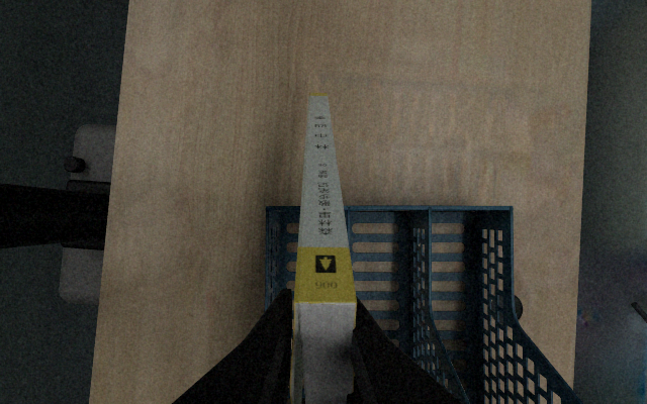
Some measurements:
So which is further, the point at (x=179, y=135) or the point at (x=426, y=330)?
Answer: The point at (x=179, y=135) is further away.
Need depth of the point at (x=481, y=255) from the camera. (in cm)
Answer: About 42.9 cm.
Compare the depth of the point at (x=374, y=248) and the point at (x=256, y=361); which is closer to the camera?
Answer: The point at (x=256, y=361) is closest.
